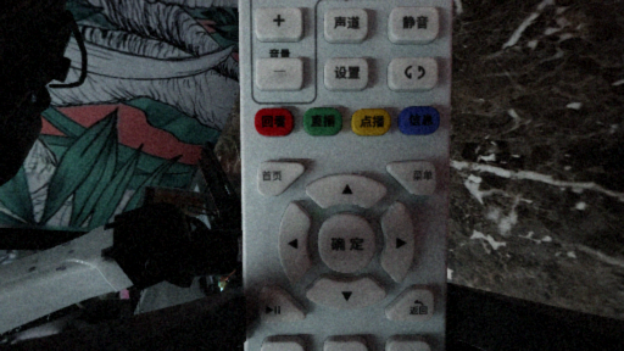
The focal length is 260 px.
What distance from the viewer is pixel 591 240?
138 millimetres

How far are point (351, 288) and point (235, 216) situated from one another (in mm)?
369

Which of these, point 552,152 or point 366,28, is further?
point 552,152

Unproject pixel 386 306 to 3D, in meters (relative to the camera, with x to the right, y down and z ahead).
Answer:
(0.017, 0.030, 0.059)

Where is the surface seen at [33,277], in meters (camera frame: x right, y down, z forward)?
(-0.259, 0.094, 0.240)

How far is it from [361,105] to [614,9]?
0.669 ft

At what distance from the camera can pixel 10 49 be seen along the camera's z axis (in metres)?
0.144

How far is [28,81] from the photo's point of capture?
0.177m

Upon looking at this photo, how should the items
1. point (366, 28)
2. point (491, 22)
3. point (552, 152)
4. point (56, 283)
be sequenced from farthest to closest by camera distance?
1. point (56, 283)
2. point (491, 22)
3. point (552, 152)
4. point (366, 28)

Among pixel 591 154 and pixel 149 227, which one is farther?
pixel 149 227

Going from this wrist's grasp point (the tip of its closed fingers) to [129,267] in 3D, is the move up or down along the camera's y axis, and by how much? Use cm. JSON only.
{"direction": "down", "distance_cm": 5.6}

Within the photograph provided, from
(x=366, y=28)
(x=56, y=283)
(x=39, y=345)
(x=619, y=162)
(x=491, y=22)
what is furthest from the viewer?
(x=56, y=283)

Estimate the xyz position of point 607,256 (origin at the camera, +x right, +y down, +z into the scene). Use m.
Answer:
(0.152, 0.042, 0.133)

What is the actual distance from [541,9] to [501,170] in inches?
4.42

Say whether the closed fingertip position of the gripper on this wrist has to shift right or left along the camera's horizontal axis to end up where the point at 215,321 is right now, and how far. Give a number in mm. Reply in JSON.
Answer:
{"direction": "left", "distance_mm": 23}

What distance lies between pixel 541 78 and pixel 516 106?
21 mm

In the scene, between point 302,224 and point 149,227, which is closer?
point 302,224

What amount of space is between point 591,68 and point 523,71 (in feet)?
0.107

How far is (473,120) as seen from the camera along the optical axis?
0.192 metres

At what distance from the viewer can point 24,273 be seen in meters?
0.241

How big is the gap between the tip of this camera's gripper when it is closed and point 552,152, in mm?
168

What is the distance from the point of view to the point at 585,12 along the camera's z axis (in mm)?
158

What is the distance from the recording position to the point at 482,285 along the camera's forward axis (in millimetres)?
168

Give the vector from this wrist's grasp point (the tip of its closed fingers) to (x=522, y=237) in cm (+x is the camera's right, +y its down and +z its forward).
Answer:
(12.1, -0.1, 8.4)

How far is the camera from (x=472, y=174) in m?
0.185

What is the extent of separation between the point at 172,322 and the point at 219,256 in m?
0.328

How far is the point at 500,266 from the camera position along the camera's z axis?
163 millimetres
